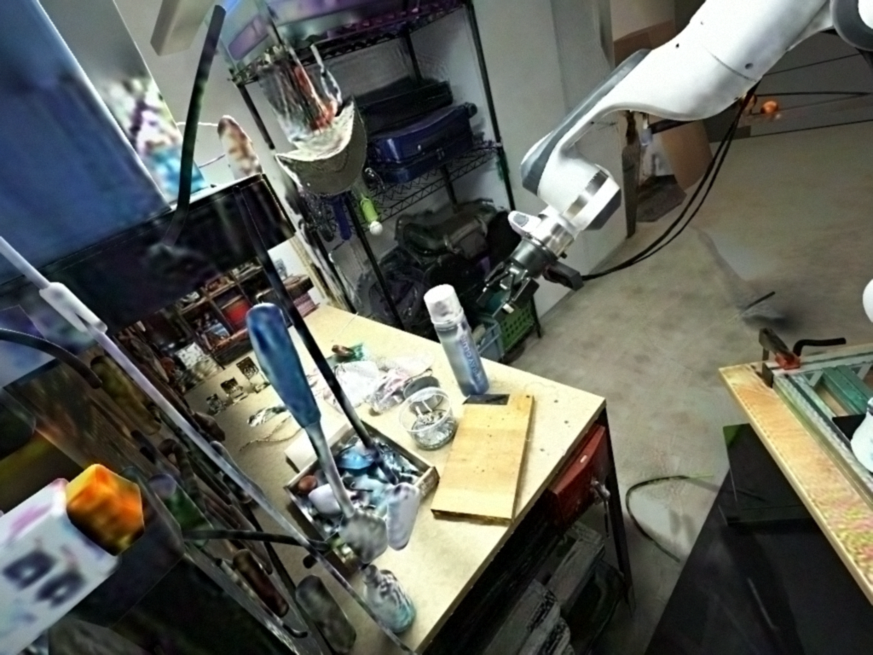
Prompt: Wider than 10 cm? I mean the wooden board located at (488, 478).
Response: Yes

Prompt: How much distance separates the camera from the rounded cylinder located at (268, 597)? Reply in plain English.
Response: The depth is 42.7 cm.

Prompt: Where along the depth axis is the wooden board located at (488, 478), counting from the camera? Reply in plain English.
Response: Estimated at 66.8 cm.

